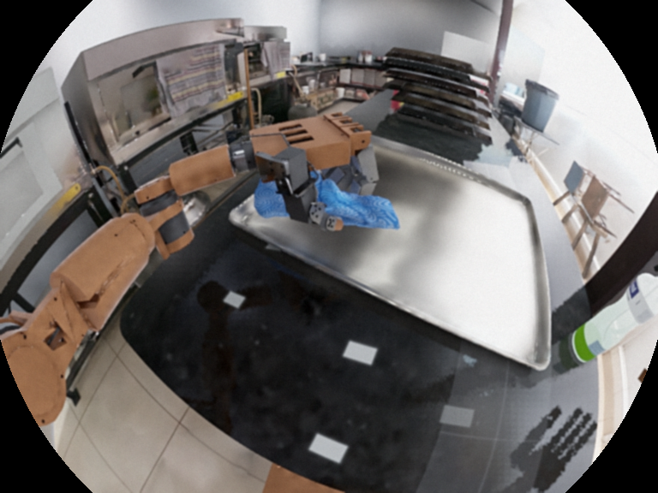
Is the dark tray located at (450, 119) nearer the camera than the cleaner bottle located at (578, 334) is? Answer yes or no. no
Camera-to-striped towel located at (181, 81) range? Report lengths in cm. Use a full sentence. The distance from the camera to the striped towel located at (181, 81) comes out to 79.7 centimetres.
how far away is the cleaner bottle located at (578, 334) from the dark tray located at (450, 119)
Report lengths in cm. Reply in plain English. Straight-line distance, the dark tray located at (450, 119) to the cleaner bottle located at (578, 334): 102.6 centimetres.
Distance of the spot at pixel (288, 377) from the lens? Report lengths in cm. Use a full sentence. The distance between the lens and the spot at pixel (288, 377) is 27.7 centimetres.
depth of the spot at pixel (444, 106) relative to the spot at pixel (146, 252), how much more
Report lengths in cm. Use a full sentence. Relative to the spot at pixel (146, 252), the spot at pixel (444, 106) is further back by 66.9 centimetres.
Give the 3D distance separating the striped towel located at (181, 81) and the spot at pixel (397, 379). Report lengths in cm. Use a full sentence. The straight-line distance between the striped towel located at (181, 81) and the spot at pixel (397, 379) is 139.2 centimetres.
